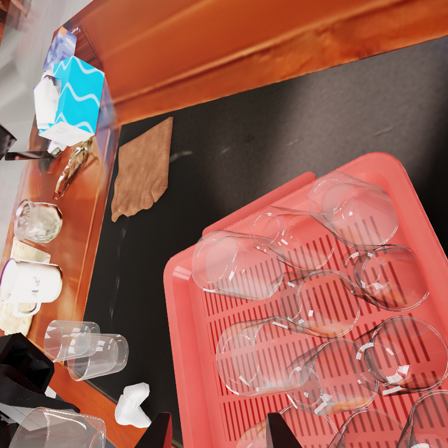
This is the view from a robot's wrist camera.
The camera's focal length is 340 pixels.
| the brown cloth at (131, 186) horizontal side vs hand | left |
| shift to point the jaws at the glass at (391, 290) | 9.0 cm to the right; 0.7 cm up |
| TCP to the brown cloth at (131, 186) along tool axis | 41.9 cm |
